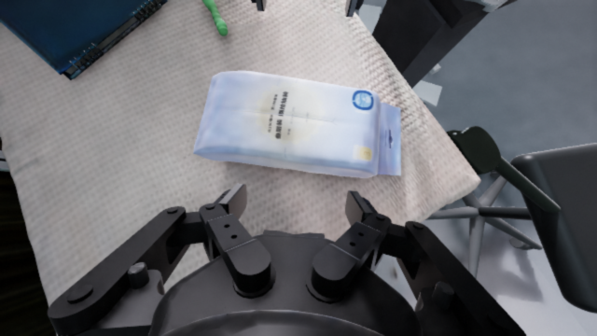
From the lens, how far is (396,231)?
0.10 m

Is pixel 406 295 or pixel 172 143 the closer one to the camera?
pixel 172 143

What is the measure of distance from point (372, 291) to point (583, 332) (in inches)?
70.76

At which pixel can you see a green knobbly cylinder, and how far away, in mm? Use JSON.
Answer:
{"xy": [224, 31], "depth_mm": 292}

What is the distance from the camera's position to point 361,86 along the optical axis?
286mm

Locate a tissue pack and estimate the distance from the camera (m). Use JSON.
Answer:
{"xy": [242, 116], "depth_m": 0.205}

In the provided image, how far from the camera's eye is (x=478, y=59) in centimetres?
118.6

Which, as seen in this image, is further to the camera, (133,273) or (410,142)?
(410,142)

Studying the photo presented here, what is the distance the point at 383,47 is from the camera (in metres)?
0.45

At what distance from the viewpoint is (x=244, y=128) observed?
20.2cm

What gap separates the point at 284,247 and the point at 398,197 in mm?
231

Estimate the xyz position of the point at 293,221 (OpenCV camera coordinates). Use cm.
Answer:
(-0.7, 7.5, 24.5)

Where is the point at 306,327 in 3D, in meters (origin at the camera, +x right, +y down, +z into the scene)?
(0.001, 0.024, 0.026)

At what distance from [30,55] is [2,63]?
4.3 centimetres

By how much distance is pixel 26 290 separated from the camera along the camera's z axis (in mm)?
360

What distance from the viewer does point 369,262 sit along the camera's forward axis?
0.280 ft

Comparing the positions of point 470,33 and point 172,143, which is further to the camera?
point 470,33

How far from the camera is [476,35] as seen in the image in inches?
48.22

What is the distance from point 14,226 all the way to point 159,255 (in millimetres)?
657
